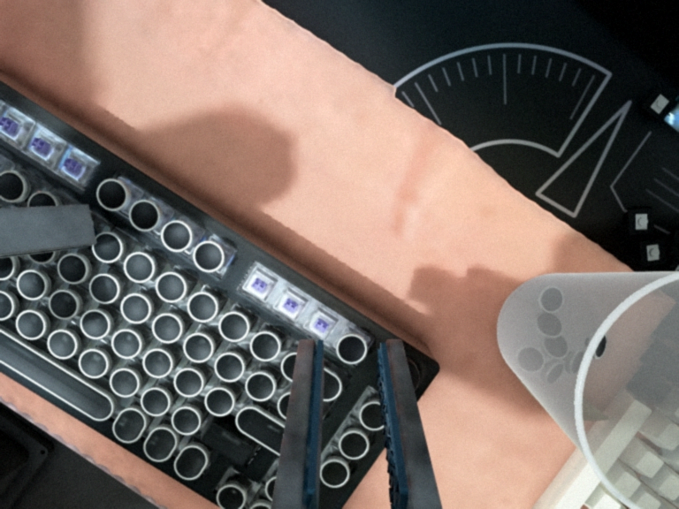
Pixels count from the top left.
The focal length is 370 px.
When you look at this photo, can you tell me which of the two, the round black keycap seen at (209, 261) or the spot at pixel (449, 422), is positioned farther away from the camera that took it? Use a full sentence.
Of the round black keycap seen at (209, 261) and the spot at pixel (449, 422), the one with the larger depth is the spot at pixel (449, 422).
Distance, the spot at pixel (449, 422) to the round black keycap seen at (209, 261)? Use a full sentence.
The direct distance between the spot at pixel (449, 422) and the round black keycap seen at (209, 261) works out to 6.8 inches.
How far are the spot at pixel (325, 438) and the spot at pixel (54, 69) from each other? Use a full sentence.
The segment joining the spot at pixel (325, 438) and the spot at pixel (54, 69) has a length of 10.4 inches.
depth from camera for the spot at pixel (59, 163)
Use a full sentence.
The distance between the lens and the spot at pixel (59, 163) is 7.7 inches.
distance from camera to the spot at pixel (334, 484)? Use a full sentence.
Measured from the camera, the spot at pixel (334, 484) is 7.8 inches away.
